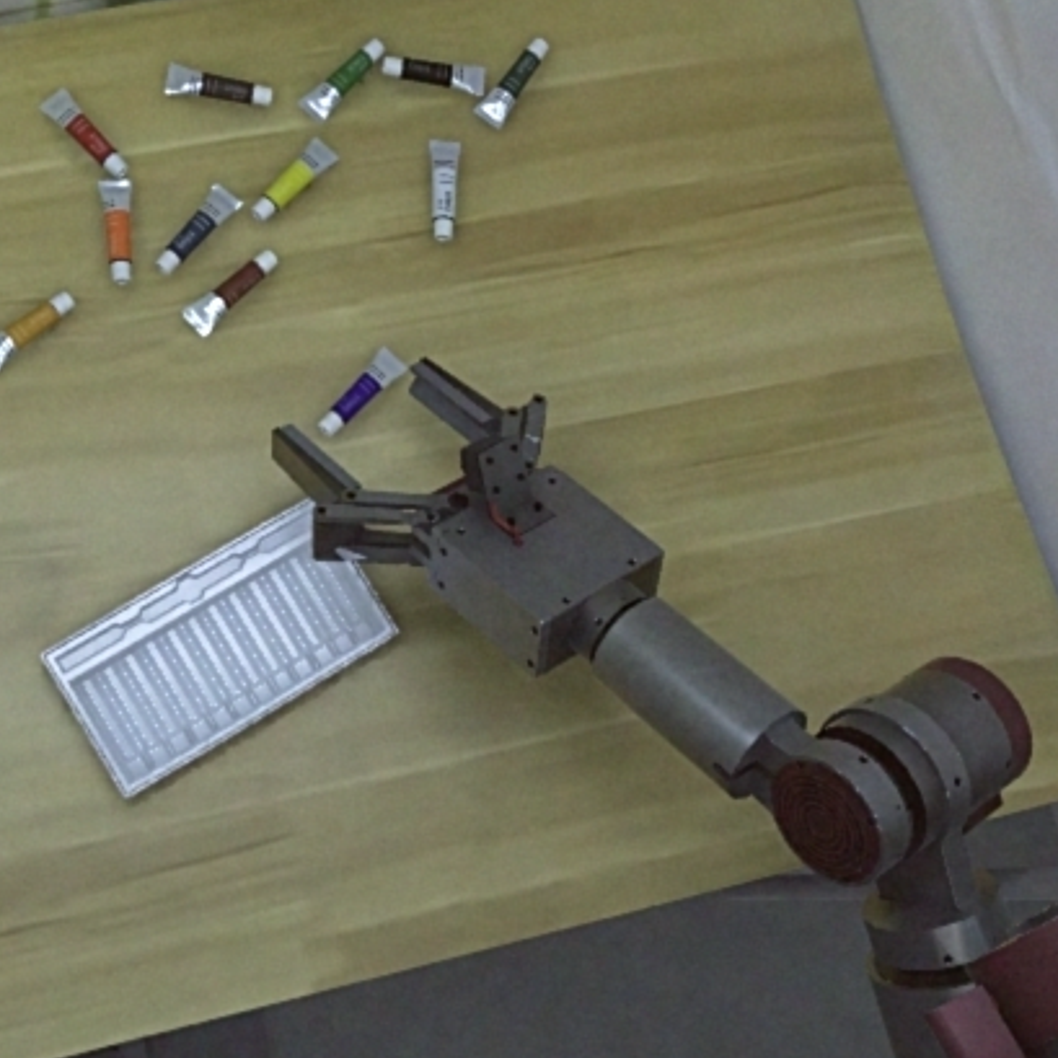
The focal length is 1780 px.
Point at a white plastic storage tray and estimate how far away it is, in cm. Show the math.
Location: (234, 627)
Endpoints: (178, 574), (262, 716)
Span in pixels = sqrt((262 - 178)^2 + (716 - 574)^2) = 165 px
Real span ≈ 9.3 cm
Depth = focal length * real span / span in pixels = 1780 * 9.3 / 165 = 100.3 cm
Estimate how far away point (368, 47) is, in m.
1.099
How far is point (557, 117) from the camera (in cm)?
112.0
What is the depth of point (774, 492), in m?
1.087
